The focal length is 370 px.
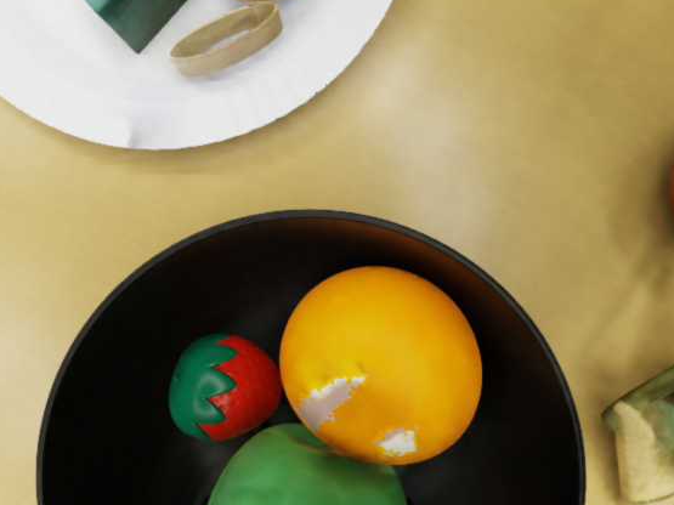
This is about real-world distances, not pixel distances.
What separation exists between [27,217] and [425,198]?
19.1 cm

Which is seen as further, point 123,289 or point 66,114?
point 66,114

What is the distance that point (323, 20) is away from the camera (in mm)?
163

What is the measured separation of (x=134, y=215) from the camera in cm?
17.5

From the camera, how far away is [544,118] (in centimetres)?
17.8

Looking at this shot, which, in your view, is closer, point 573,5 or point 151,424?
point 151,424

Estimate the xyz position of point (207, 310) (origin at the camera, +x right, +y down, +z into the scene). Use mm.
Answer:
(-57, 25, 159)

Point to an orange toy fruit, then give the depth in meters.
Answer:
(350, 342), 0.110 meters

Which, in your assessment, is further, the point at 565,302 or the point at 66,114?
the point at 565,302

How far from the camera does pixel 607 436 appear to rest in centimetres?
18.2

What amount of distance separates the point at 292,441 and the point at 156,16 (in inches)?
7.31

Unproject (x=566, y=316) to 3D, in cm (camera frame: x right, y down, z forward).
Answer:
(11.0, 3.1, 18.0)

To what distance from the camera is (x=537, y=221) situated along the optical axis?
0.18 m

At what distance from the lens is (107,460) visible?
0.13 m

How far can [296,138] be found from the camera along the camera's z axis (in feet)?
0.58

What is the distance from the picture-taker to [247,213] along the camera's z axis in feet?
0.58

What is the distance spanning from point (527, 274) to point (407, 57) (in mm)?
117

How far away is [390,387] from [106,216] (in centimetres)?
15.4

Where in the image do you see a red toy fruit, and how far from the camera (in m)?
[226, 380], 0.132 m
